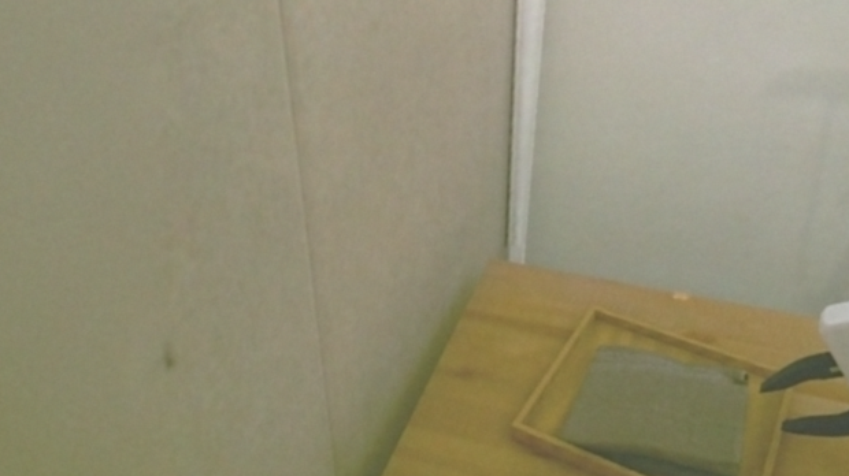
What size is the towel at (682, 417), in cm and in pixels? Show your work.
Actual size ≈ 20.5 cm
Edges: (579, 390), (744, 434)
Size in pixels = sqrt((744 - 579)^2 + (434 - 390)^2) = 171 px
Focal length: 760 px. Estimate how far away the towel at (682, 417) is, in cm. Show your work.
Depth = focal length * actual size / size in pixels = 760 * 20.5 / 171 = 91.1 cm
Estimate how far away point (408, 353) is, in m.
1.050
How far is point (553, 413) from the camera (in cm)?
95.4
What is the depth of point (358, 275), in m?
0.835
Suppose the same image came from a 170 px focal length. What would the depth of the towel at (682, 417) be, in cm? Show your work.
Depth = focal length * actual size / size in pixels = 170 * 20.5 / 171 = 20.4 cm
